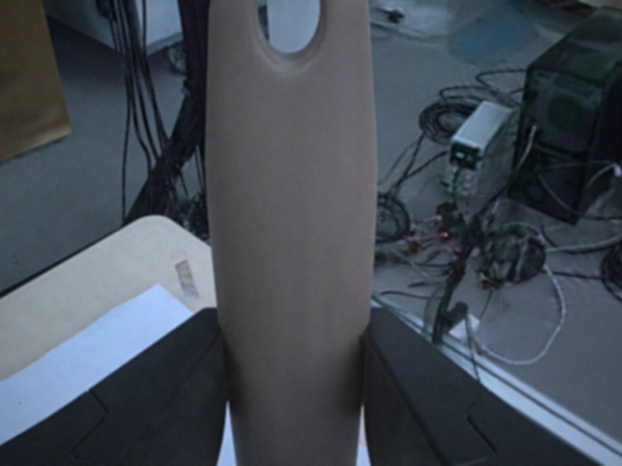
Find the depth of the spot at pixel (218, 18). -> 9.2 cm.
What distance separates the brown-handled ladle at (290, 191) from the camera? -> 9.6 cm.
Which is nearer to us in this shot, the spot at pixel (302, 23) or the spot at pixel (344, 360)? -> The spot at pixel (344, 360).
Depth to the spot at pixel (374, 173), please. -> 10.1 cm.
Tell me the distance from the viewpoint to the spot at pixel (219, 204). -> 9.9 cm.
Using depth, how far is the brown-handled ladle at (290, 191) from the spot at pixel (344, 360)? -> 2.8 cm.
